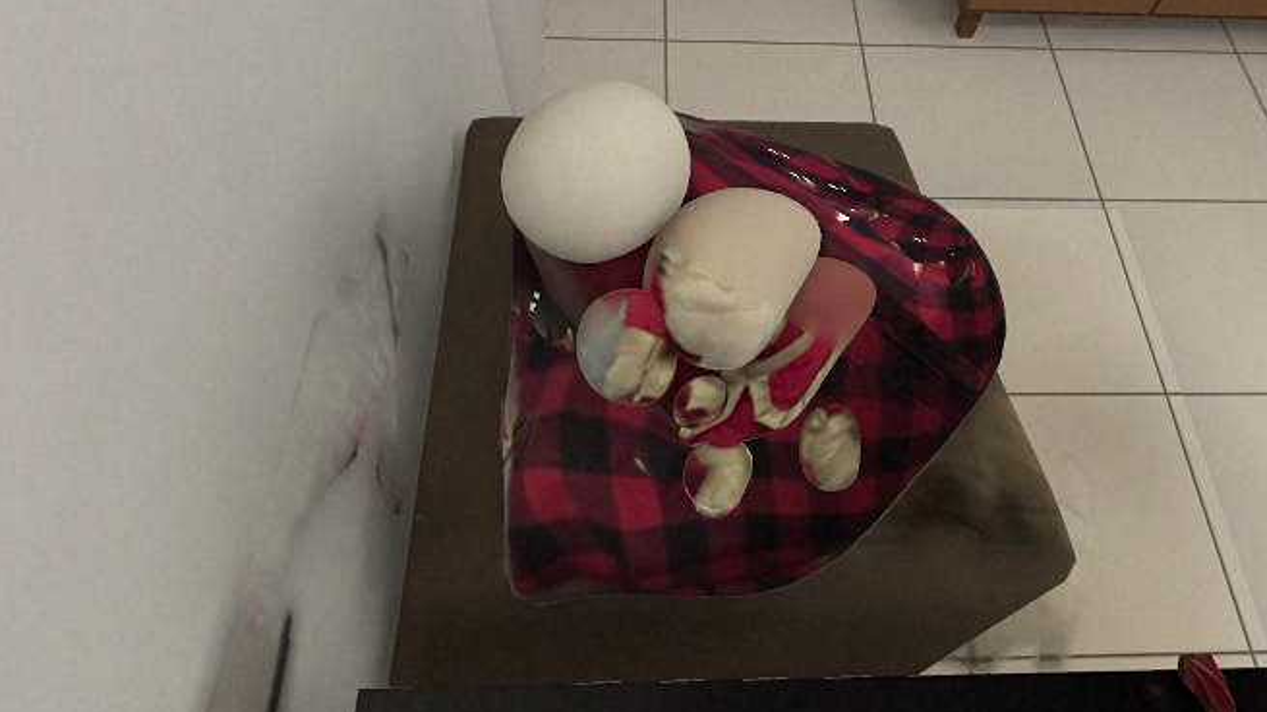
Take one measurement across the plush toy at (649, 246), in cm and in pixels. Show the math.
Real size ≈ 24.9 cm
Endpoints: (529, 114), (800, 413)
Size in pixels = √((800 − 529)² + (413 − 114)²) = 404 px
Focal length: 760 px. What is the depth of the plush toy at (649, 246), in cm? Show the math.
Depth = focal length × real size / size in pixels = 760 × 24.9 / 404 = 46.8 cm
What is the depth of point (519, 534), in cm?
54.8
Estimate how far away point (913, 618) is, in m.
0.692
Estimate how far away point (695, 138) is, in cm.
69.3
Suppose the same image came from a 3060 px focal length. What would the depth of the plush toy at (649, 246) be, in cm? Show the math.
Depth = focal length × real size / size in pixels = 3060 × 24.9 / 404 = 188.6 cm
